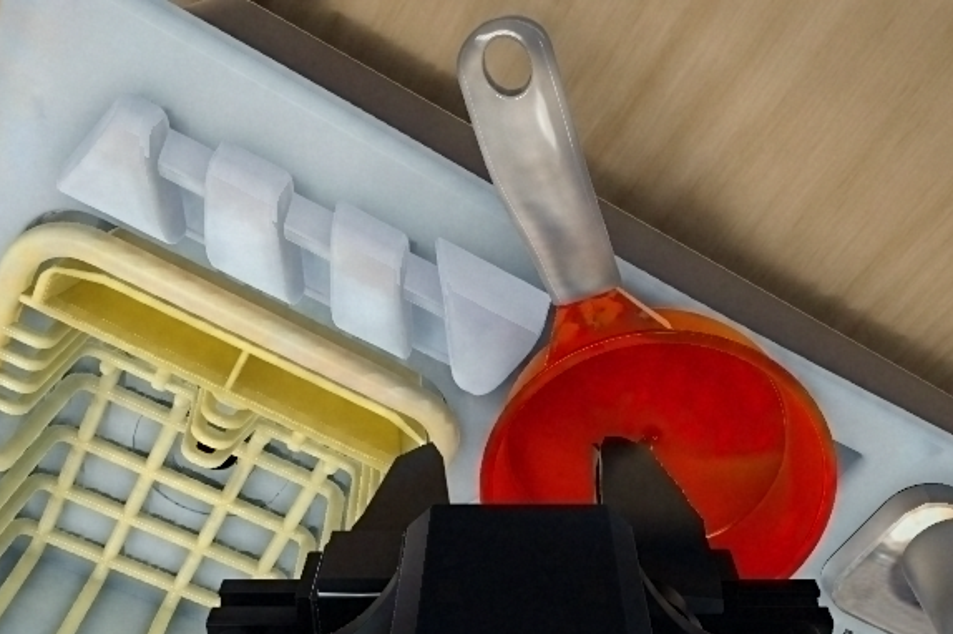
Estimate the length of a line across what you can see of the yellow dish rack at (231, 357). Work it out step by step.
True size ≈ 13.9 cm
Edge pixels: (6, 443), (457, 443)
Size in pixels = 457 - 6 = 451 px
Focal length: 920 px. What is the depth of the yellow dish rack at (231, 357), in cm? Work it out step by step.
Distance from the camera = focal length * true size / size in pixels = 920 * 13.9 / 451 = 28.4 cm
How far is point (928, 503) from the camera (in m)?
0.27
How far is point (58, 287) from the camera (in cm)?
25.0
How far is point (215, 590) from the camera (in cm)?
37.0
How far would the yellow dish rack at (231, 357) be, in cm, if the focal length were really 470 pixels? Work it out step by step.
Distance from the camera = focal length * true size / size in pixels = 470 * 13.9 / 451 = 14.5 cm
